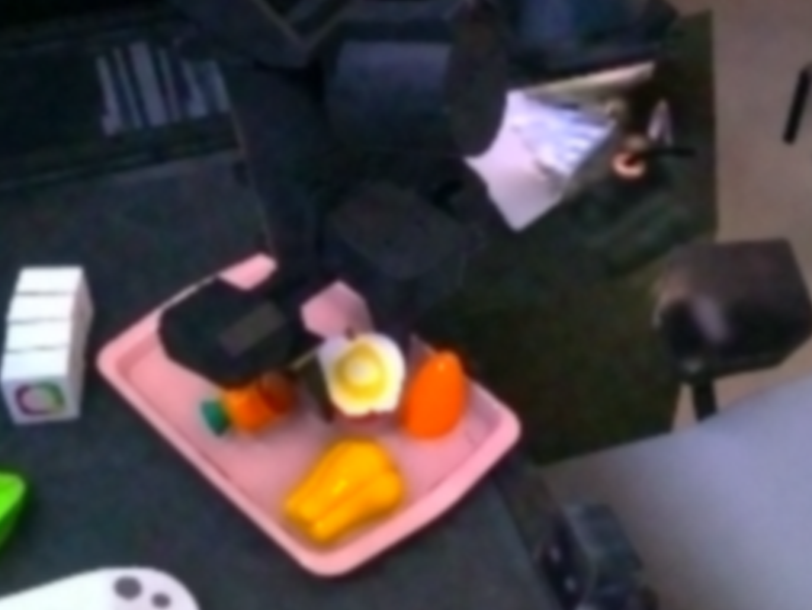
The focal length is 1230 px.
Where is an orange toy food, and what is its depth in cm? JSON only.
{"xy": [425, 396], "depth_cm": 67.0}
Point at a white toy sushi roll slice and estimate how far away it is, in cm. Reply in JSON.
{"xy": [27, 390], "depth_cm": 67.7}
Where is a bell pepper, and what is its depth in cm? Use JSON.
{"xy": [370, 489], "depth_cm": 63.3}
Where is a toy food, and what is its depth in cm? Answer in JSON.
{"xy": [364, 393], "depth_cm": 65.6}
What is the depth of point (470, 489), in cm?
65.5
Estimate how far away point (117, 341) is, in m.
0.724
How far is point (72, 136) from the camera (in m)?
0.894
